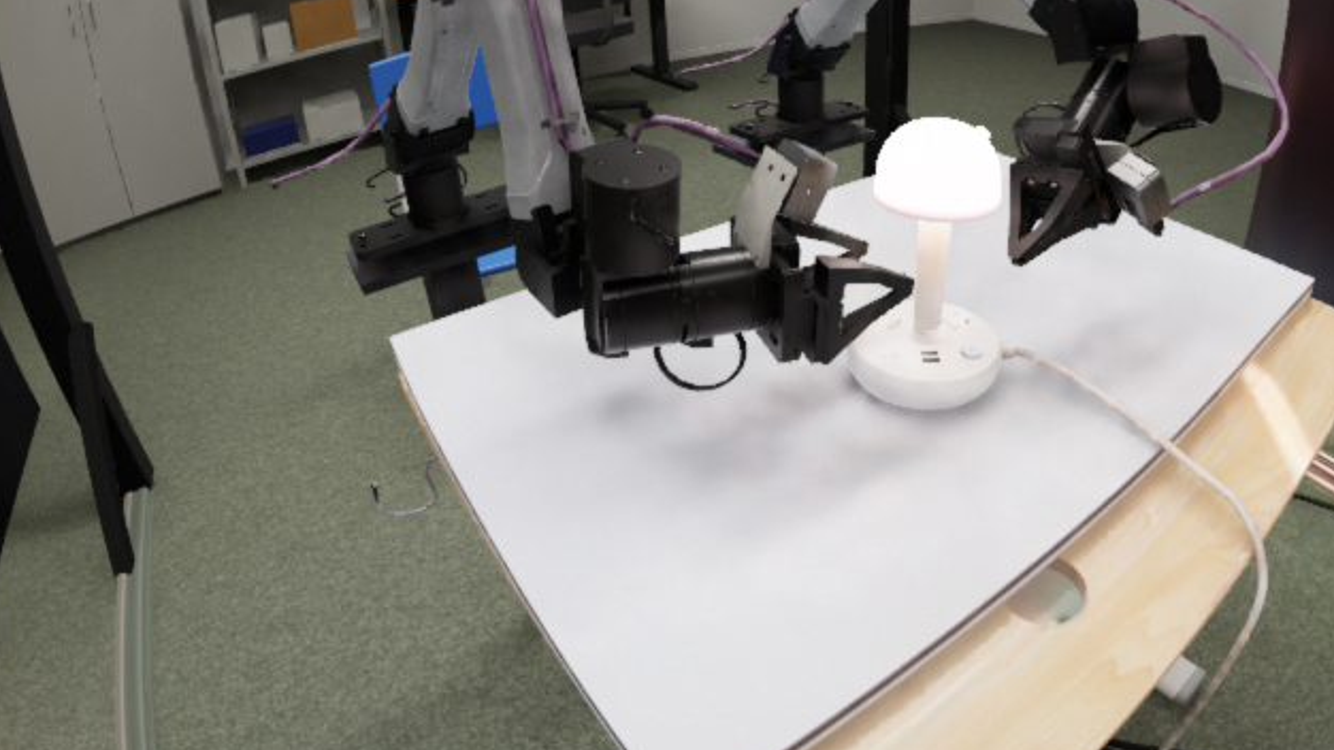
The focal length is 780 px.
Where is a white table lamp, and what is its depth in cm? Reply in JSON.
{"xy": [925, 335], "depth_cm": 56.2}
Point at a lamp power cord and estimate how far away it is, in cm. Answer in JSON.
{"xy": [1034, 356], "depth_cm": 55.9}
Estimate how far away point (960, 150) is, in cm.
47.3
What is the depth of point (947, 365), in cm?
54.0
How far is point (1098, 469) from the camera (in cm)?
47.4
